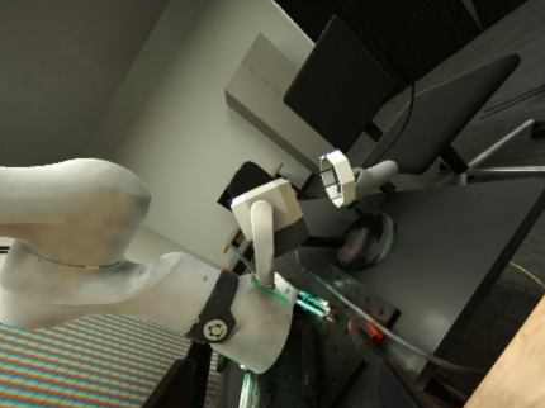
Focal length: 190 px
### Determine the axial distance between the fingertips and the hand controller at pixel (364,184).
0.195 m

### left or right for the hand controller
right

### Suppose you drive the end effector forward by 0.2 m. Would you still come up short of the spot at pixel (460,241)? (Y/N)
N

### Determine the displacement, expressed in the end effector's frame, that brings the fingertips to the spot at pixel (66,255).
left 0.262 m, up 0.025 m, forward 0.130 m

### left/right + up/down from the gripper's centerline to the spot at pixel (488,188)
right 0.227 m, up 0.103 m

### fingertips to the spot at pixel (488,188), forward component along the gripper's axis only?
0.120 m

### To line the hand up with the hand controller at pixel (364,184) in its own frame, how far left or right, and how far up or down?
right 0.121 m, up 0.118 m

